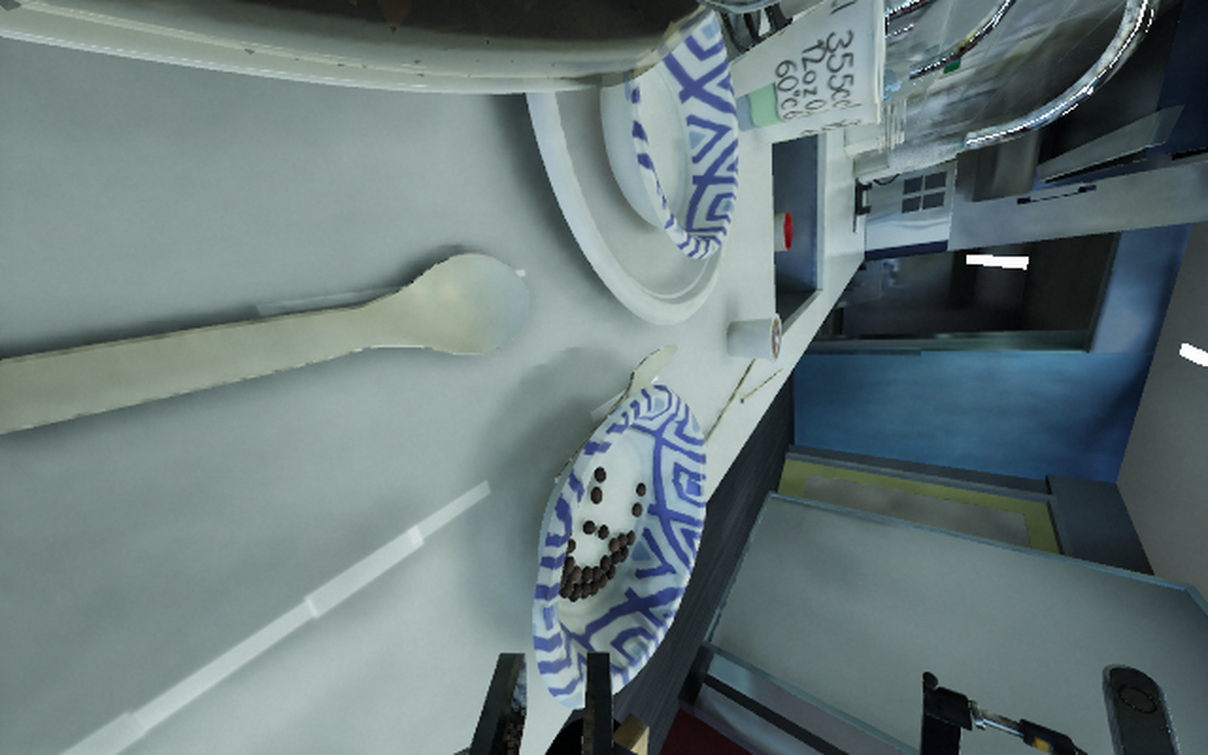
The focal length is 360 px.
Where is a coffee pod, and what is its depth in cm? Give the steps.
Location: (752, 333)
Edge pixels: (727, 338), (780, 338)
Apparent size = 780 - 727 = 53 px
Actual size ≈ 5.1 cm
Distance from the camera = focal length * actual size / apparent size = 360 * 5.1 / 53 = 34.6 cm
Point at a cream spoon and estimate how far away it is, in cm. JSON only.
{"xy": [51, 387], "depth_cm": 6.7}
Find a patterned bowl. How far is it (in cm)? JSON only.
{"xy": [671, 431], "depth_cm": 22.0}
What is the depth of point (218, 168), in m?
0.09
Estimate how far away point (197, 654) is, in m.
0.09
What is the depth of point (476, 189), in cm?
14.0
